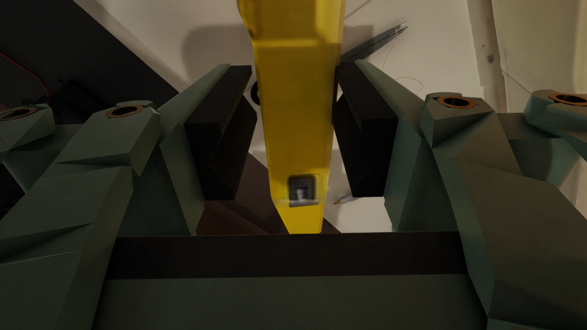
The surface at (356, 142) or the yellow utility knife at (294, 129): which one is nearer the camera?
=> The surface at (356, 142).
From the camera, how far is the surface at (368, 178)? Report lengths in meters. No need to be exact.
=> 0.06m.
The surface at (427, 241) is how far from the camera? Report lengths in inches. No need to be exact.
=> 1in.
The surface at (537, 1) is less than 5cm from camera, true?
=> No.
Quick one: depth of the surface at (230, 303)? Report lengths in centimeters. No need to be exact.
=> 2cm.
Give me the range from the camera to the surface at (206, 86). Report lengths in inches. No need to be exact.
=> 3in.
